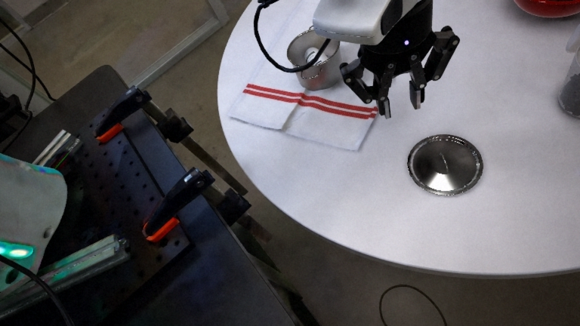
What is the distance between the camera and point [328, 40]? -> approximately 36.3 centimeters
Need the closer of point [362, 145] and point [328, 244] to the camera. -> point [362, 145]
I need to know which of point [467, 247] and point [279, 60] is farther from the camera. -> point [279, 60]
